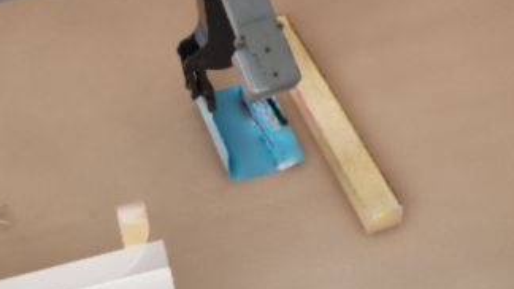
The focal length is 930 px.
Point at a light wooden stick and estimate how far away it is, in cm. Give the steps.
Pixel: (362, 181)
Edge pixels: (312, 133), (347, 113)
Size in pixels = sqrt((347 - 312)^2 + (133 - 113)^2) = 40 px
Actual size: about 4.0 cm
Distance = focal length * actual size / size in pixels = 930 * 4.0 / 40 = 93.0 cm
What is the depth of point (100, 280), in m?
0.570
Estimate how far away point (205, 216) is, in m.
0.872
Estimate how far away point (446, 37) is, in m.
1.005
